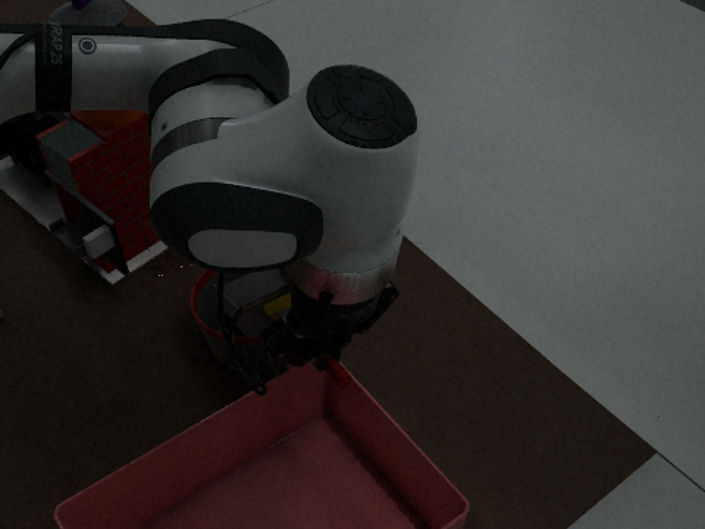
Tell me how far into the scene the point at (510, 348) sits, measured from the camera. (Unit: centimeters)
The camera sees the point at (510, 348) at a depth of 102.7 cm.
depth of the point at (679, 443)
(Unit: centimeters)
Relative to the camera, the point at (679, 443) sits at a depth of 93.0 cm.
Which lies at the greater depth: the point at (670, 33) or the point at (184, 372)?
Seen from the camera, of the point at (670, 33) and the point at (184, 372) the further one is the point at (670, 33).
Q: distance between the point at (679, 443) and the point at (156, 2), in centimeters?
A straight line from the point at (679, 443) to the point at (156, 2) would be 129.1 cm long.
